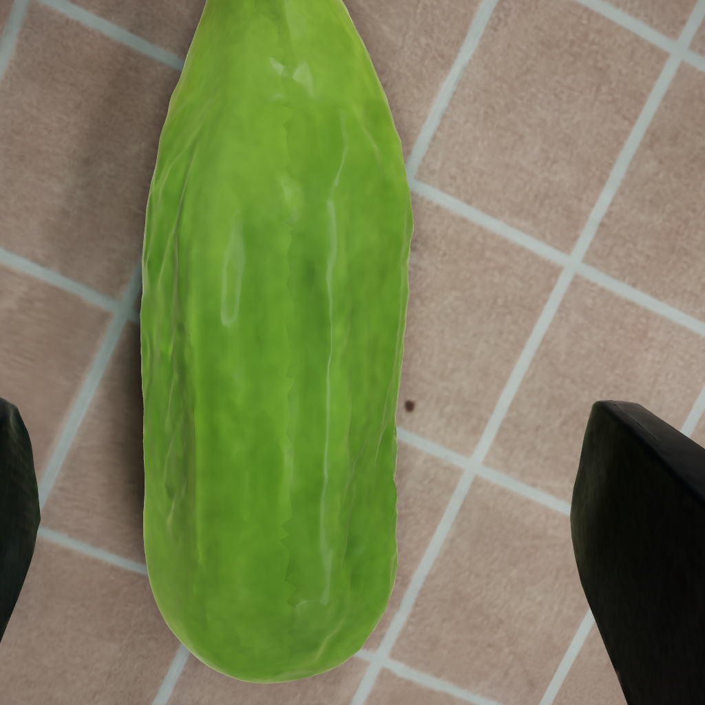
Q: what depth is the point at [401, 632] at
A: From the viewpoint of this photo, the point at [401, 632] is 182 mm away.
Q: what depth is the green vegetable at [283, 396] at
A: From the viewpoint of this photo, the green vegetable at [283, 396] is 129 mm away.
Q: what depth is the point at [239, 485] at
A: From the viewpoint of this photo, the point at [239, 485] is 129 mm away.
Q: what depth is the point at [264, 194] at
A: From the viewpoint of this photo, the point at [264, 194] is 126 mm away.
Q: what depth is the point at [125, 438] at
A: From the viewpoint of this photo, the point at [125, 438] is 168 mm away.
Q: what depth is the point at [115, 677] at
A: From the viewpoint of this photo, the point at [115, 677] is 178 mm away.
